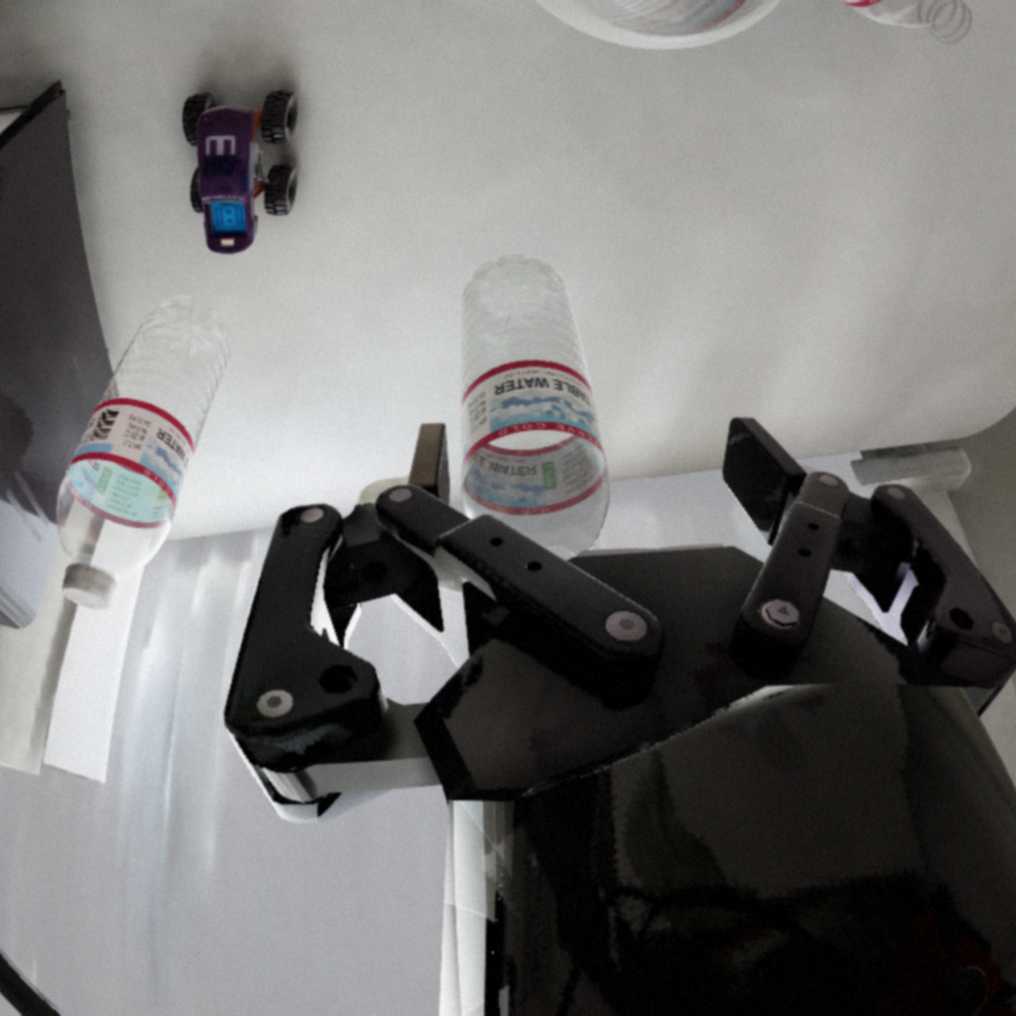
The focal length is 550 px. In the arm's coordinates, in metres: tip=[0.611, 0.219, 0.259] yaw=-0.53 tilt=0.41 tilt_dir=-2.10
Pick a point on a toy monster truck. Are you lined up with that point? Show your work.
Toy monster truck: at (213, 184)
Where the gripper would land: (534, 195)
Offset right in the image ≈ -0.146 m
Offset up in the image ≈ 0.047 m
Image right, in the arm's axes = (cos(yaw), sin(yaw)) = (cos(-0.53), sin(-0.53)) = (0.863, -0.506)
Image up, in the arm's axes = (-sin(yaw), cos(yaw)) = (0.506, 0.863)
Move = offset right × image right + offset up × image up = -0.146 × (0.863, -0.506) + 0.047 × (0.506, 0.863) = (-0.102, 0.114) m
Goal = tip + move = (0.611, 0.219) + (-0.102, 0.114) = (0.509, 0.333) m
Length of the move = √((-0.102)² + 0.114²) = 0.153 m
Lined up (within 0.02 m)? 0.153 ≥ 0.02, so no
